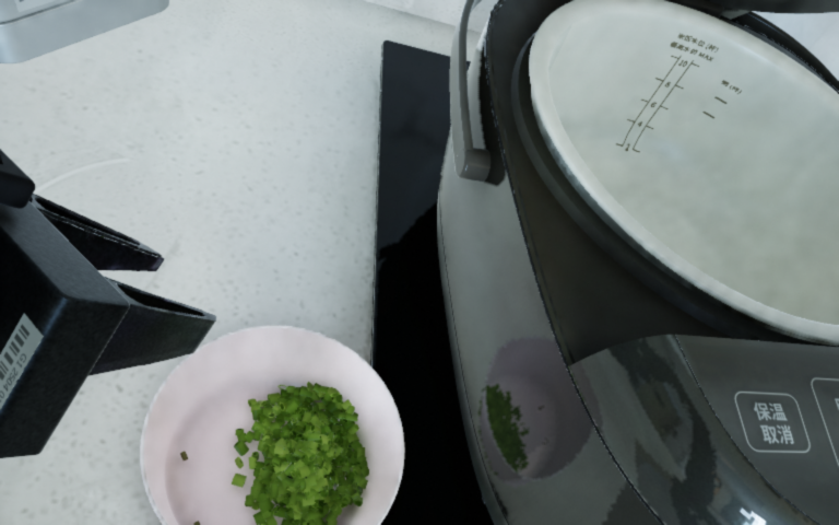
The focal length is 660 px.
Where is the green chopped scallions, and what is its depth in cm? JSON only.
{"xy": [298, 457], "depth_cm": 33.5}
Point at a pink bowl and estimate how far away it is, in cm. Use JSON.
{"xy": [188, 489], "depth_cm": 32.1}
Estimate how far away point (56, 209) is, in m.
0.223
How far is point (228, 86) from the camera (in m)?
0.487
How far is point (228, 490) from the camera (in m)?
0.326
